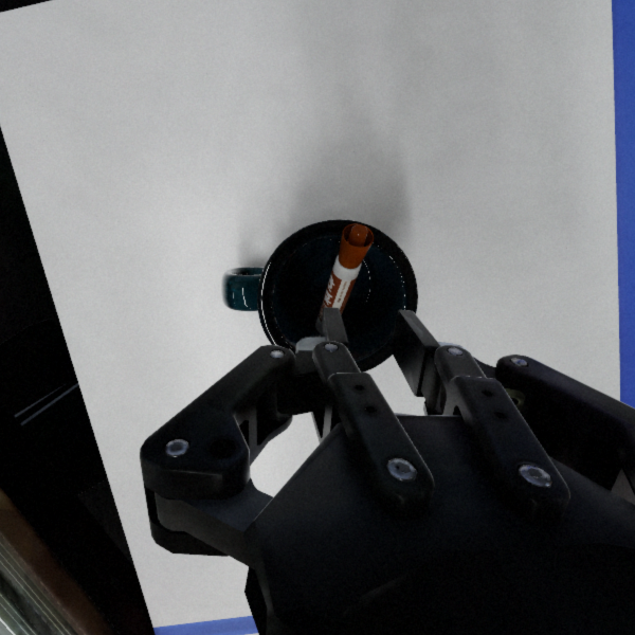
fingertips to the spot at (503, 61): 5 inches to the right / 6 inches up / 7 inches forward
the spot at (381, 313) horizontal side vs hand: right
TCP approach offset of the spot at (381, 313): 4 inches
